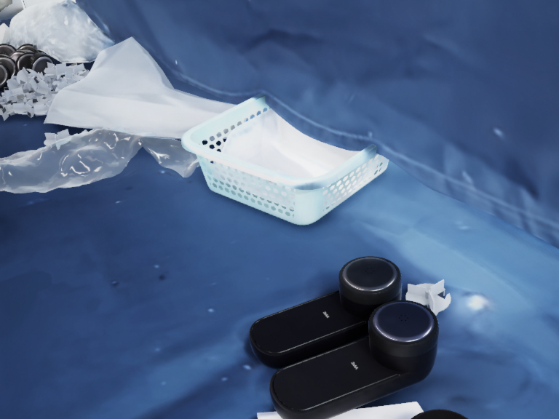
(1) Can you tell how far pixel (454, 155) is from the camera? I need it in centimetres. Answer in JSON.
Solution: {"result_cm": 70.4}
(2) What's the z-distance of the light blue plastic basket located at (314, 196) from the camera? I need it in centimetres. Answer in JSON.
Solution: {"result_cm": 73.6}
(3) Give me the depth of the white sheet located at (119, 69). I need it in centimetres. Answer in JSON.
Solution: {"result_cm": 114.0}
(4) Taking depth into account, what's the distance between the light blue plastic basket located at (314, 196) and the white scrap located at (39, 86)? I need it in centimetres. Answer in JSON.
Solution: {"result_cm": 66.4}
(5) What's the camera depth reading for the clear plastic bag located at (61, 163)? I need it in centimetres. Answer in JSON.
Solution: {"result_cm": 94.5}
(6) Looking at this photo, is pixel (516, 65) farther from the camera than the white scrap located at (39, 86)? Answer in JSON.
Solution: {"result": false}
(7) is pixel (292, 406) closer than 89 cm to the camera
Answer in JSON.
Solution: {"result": true}
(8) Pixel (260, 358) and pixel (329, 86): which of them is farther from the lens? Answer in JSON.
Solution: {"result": "pixel (329, 86)"}
